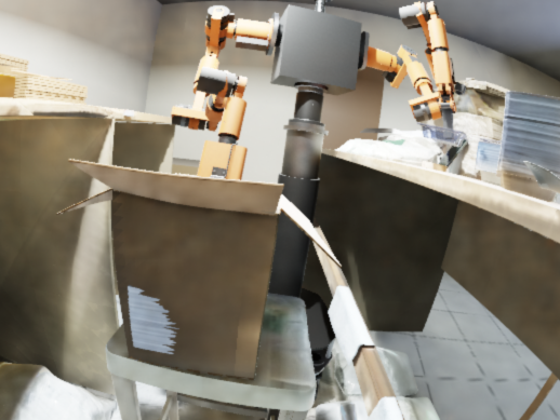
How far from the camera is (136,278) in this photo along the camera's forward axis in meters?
0.401

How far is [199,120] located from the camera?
83.3cm

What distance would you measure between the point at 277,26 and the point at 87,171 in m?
0.854

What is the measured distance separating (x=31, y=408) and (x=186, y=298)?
939mm

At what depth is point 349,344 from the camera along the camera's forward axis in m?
0.491

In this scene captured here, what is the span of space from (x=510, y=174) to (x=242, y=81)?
19.83 inches

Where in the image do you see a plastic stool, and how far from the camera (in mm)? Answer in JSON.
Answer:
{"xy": [289, 347], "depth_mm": 558}

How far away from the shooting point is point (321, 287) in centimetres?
174.3

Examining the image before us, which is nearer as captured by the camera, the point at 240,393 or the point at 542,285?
the point at 240,393

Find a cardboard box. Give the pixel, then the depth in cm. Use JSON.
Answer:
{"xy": [173, 234], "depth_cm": 38.7}

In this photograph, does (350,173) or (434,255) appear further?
(434,255)

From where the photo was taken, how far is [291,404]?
448mm

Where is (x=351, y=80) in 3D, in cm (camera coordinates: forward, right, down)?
(96.8, 25.5, -45.7)

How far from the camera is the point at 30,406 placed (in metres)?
0.619

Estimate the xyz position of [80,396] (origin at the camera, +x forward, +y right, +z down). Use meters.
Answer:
(0.788, -0.744, 0.698)

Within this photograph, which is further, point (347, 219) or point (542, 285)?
point (347, 219)

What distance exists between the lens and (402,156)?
0.985 meters

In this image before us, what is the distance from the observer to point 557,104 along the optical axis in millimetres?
239

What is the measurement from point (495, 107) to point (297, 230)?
2.919 ft
